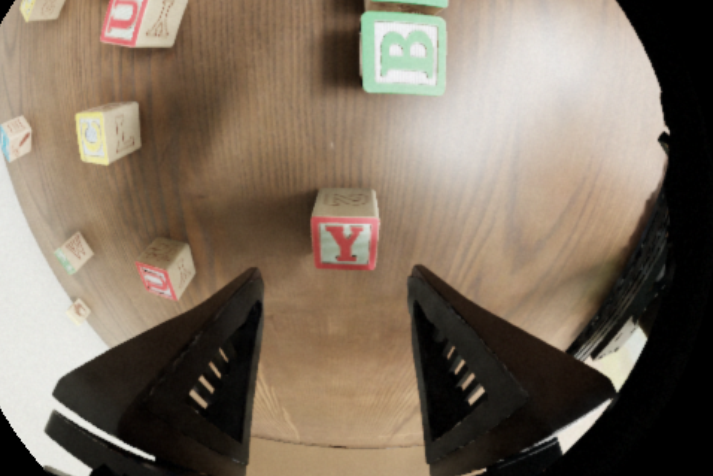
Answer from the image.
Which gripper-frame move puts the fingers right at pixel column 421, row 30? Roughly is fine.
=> Right by 3 cm, up by 9 cm, forward by 2 cm.
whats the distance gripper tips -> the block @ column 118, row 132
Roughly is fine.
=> 14 cm.
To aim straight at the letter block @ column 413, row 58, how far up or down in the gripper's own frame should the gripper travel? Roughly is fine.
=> Up by 8 cm.
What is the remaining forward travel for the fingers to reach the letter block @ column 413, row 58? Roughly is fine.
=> 2 cm.
